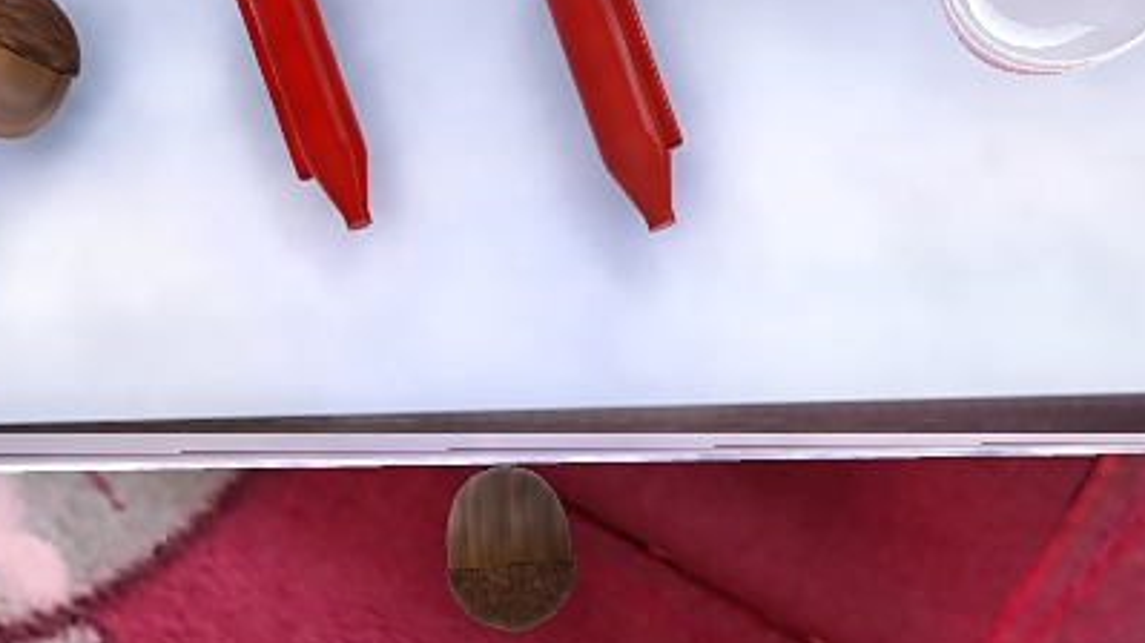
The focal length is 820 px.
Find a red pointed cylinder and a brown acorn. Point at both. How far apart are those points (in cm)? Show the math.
Red pointed cylinder: at (271, 4), depth ≈ 11.5 cm
Brown acorn: at (497, 575), depth ≈ 10.7 cm
Offset in the image plane ≈ 8.5 cm
Depth offset = 11.5 - 10.7 = 0.8 cm
Total distance = sqrt(offset in the image plane^2 + depth offset^2) = sqrt(8.5^2 + 0.8^2) = 8.5 cm
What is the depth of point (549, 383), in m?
0.122
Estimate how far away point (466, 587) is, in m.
0.110
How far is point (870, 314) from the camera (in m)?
0.118
